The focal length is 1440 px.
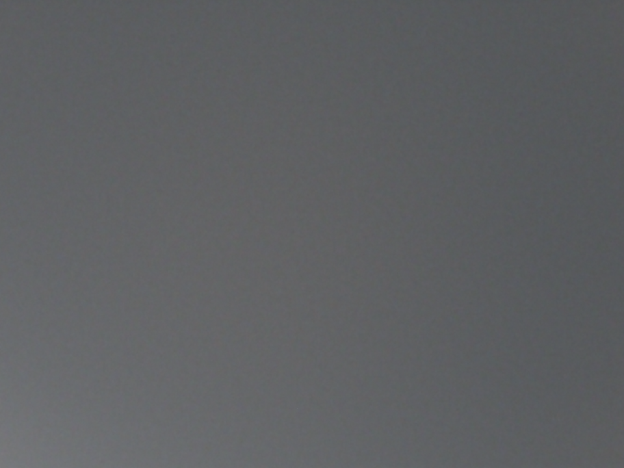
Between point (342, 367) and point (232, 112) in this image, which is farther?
point (342, 367)

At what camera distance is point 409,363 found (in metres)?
3.426

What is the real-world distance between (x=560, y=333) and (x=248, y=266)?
2.440ft

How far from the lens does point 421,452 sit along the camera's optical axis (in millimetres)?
3605

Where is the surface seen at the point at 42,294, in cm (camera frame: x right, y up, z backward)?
(-70.0, -15.6, -373.3)

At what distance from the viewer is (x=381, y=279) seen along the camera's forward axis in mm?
3290

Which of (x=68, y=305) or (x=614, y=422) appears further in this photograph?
(x=68, y=305)

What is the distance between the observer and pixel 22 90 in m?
3.313

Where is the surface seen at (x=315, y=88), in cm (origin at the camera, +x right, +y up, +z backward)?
(0.7, 30.5, -302.0)

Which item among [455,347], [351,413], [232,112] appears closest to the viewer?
[232,112]

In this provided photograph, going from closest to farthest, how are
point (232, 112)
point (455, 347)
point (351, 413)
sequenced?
point (232, 112), point (455, 347), point (351, 413)

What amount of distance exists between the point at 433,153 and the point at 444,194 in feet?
0.345

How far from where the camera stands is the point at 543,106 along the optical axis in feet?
9.373

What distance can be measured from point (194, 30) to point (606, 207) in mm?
932

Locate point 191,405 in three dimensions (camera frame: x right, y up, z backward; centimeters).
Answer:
(-31.8, -45.2, -380.2)

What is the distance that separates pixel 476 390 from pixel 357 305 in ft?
1.146

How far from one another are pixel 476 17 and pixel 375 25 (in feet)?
0.694

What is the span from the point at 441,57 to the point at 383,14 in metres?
0.144

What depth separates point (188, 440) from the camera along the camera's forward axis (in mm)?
3899

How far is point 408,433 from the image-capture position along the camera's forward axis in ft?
11.742

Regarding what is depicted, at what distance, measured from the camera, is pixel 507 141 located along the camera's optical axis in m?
2.937

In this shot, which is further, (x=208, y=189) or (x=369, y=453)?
(x=369, y=453)

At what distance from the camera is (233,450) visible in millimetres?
3857
